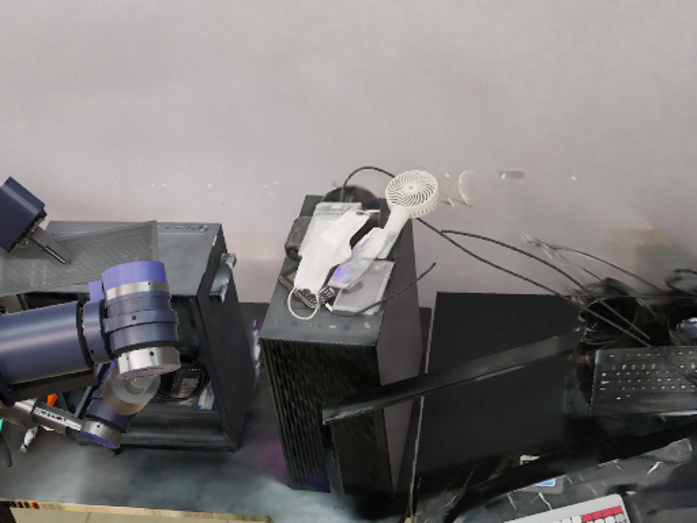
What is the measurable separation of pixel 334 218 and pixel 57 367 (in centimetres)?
71.7

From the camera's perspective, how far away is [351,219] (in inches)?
87.41

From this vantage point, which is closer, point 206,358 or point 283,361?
point 283,361

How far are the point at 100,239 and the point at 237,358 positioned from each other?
38.3cm

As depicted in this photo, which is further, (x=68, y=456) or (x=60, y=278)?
(x=68, y=456)

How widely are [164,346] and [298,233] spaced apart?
600mm

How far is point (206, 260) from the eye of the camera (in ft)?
7.312

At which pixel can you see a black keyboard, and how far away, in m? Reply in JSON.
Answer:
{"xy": [652, 376], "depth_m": 2.398}

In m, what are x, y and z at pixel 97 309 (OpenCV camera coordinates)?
(-0.362, 0.070, 1.702)

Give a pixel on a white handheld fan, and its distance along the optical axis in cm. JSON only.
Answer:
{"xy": [413, 200], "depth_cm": 229.9}

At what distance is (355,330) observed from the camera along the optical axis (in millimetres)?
2077

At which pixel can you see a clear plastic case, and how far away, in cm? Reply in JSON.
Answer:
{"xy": [373, 290], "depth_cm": 213.3}

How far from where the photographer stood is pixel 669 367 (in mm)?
2413

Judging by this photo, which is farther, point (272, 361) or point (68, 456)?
point (68, 456)

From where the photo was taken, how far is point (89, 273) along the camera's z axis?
2.233 metres

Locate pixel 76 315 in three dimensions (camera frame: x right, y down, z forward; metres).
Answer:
(-0.396, 0.078, 1.719)

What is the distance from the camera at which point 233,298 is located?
2410 millimetres

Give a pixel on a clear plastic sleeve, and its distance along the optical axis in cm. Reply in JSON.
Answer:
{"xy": [345, 278], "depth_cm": 215.9}

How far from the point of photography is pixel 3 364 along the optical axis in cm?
168.6

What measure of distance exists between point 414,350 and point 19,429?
0.877 m

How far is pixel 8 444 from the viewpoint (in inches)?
100.12

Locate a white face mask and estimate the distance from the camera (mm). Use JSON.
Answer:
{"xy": [324, 254], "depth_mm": 2179}
